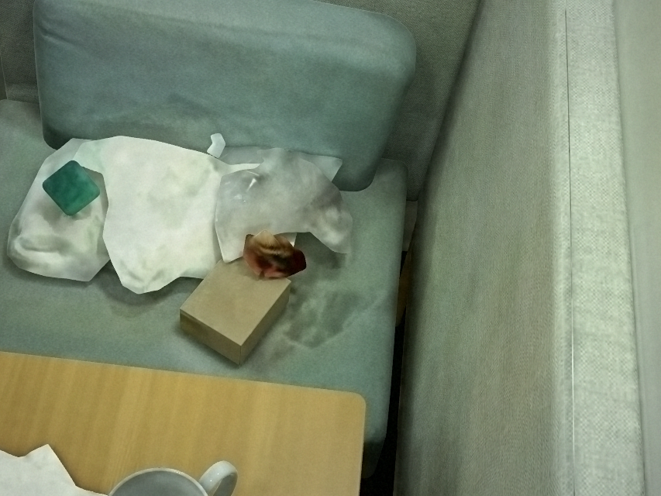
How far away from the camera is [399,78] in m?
1.47

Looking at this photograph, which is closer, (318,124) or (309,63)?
(309,63)

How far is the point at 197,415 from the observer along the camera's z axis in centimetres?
111.6

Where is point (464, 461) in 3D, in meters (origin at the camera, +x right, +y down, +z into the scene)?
(0.128, 0.204, 1.107)

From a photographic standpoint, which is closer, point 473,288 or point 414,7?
point 473,288

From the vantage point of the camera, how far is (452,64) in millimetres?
1582

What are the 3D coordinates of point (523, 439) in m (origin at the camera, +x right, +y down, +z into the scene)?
(0.148, 0.147, 0.886)

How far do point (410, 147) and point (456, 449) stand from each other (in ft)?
2.21

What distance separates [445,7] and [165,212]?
1.480ft

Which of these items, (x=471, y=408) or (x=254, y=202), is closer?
(x=471, y=408)

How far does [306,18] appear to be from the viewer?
4.761ft

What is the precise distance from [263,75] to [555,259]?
2.287ft

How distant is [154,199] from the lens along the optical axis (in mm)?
1531

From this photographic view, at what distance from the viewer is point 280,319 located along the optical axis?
1545 millimetres

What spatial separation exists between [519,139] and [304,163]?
492 millimetres

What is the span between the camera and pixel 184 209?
59.91 inches

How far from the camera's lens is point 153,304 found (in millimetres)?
1539
